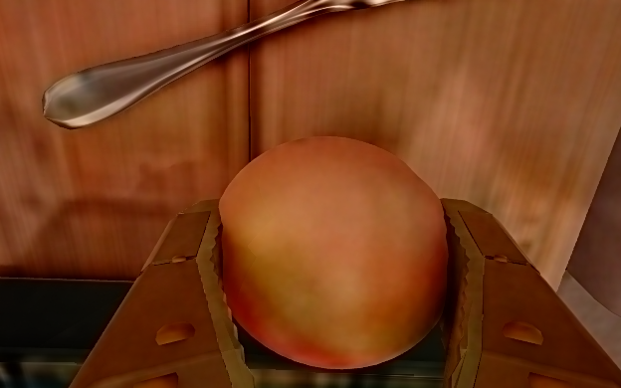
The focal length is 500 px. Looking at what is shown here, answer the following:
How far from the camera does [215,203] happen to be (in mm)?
149

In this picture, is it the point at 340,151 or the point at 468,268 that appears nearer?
the point at 468,268

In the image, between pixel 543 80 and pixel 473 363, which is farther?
pixel 543 80

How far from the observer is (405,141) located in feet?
0.68

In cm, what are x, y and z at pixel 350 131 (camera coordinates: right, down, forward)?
(1.6, -2.5, 20.4)

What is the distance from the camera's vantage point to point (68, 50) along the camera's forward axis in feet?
0.61

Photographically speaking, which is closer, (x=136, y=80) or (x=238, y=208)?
(x=238, y=208)

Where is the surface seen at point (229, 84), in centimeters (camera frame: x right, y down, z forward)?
(-3.1, -4.2, 19.4)

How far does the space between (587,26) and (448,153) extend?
6.8 cm

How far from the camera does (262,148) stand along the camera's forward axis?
207 mm

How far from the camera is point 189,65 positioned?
0.599 feet

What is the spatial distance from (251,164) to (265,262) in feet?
0.11

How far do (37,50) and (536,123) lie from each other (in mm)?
195

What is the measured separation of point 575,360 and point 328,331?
0.06 m

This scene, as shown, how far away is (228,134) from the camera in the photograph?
204 mm

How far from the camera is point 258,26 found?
0.17 m

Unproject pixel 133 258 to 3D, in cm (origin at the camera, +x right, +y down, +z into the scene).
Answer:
(-8.2, 3.0, 23.4)

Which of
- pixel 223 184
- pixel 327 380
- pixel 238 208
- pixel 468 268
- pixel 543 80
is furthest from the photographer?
pixel 223 184

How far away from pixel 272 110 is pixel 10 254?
142mm

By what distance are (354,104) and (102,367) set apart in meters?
0.14

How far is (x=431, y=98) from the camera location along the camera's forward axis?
7.75 inches

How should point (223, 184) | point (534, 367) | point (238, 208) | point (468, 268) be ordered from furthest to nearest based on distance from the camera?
1. point (223, 184)
2. point (238, 208)
3. point (468, 268)
4. point (534, 367)

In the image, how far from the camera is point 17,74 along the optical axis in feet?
0.63
